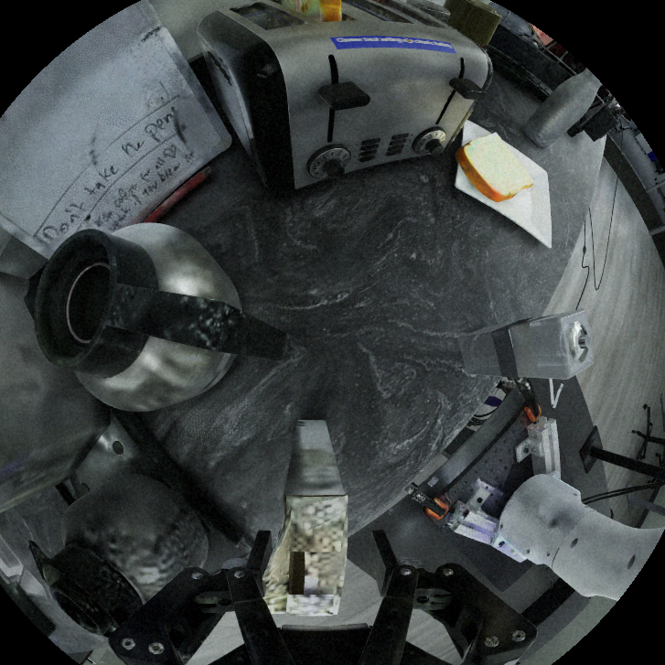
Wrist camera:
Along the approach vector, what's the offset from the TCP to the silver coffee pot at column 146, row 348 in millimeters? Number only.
12

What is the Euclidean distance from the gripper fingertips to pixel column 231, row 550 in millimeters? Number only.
211

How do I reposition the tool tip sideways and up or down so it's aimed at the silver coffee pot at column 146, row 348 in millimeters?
left 113; up 115

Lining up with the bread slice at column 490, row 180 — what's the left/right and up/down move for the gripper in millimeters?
right 233; up 351

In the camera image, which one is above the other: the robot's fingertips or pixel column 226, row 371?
pixel column 226, row 371

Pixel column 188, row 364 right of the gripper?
no

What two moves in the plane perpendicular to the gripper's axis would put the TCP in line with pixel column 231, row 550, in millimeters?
left 106; down 123

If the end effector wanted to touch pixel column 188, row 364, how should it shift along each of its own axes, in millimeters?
left 92; up 105; forward 35

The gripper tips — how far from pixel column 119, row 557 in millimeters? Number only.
187

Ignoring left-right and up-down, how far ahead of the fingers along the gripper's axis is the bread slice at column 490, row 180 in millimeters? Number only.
103

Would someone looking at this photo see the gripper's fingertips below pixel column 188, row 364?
yes

